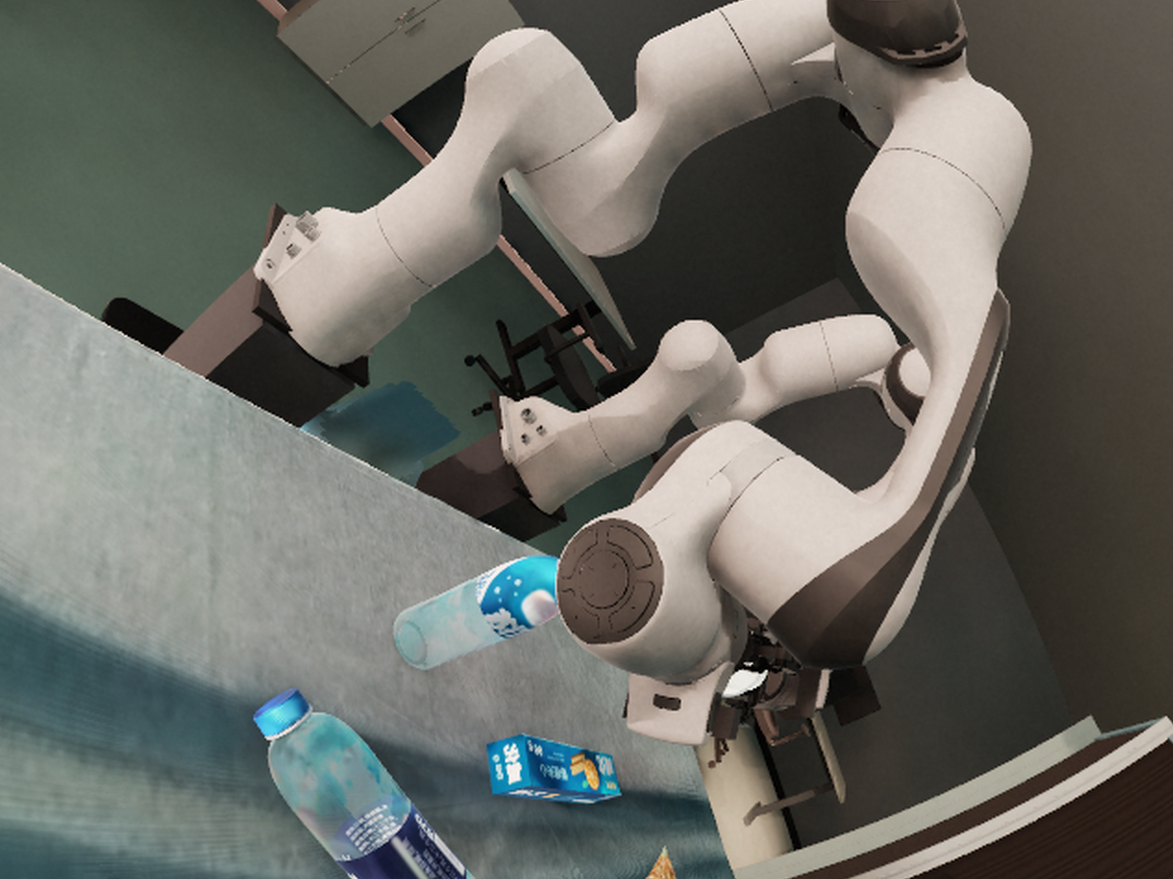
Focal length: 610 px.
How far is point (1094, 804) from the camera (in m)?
0.784
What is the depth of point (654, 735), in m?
0.427
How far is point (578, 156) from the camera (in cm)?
50.5
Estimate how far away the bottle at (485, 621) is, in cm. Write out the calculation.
Real size ≈ 5.7 cm
Endpoints: (469, 581), (494, 643)
Apparent size = √((494 − 469)² + (643 − 581)²) = 67 px
Depth = focal length × real size / apparent size = 610 × 5.7 / 67 = 51.9 cm
